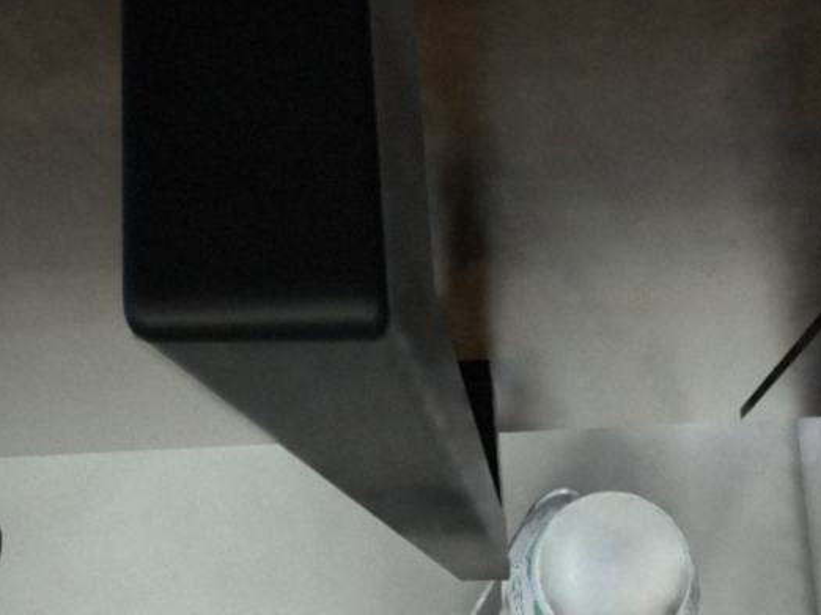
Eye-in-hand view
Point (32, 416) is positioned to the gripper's left.
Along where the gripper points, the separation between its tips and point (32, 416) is three inches.
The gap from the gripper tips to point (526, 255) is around two inches.
